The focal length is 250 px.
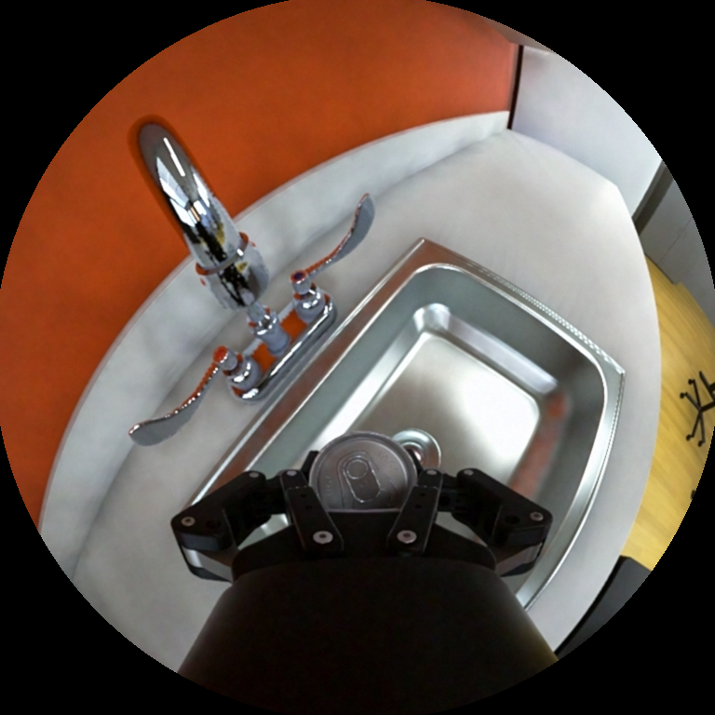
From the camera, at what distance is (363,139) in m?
0.289

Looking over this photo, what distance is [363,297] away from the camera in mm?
283

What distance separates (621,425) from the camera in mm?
181

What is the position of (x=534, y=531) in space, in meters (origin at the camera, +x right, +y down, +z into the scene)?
(0.060, 0.059, 0.055)

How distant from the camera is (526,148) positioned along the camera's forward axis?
55.4cm

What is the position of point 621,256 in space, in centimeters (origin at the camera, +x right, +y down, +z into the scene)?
(58.5, -22.4, 29.8)

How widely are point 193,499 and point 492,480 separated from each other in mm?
279

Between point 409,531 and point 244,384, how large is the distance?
204 millimetres

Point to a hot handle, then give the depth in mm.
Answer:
[236, 370], 212 mm

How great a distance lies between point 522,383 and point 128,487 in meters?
0.594

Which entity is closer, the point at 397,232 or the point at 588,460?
the point at 588,460

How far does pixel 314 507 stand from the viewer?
7.8cm

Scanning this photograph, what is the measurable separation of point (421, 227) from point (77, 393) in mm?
507

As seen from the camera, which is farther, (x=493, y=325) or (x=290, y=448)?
(x=493, y=325)

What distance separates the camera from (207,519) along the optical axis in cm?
6.5

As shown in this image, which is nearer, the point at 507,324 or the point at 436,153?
the point at 507,324

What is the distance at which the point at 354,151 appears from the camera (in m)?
0.284

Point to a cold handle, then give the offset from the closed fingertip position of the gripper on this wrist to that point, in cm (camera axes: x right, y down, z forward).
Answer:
[305,299], offset (-5.3, -12.9, 7.6)

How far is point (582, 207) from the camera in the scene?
1.227 feet
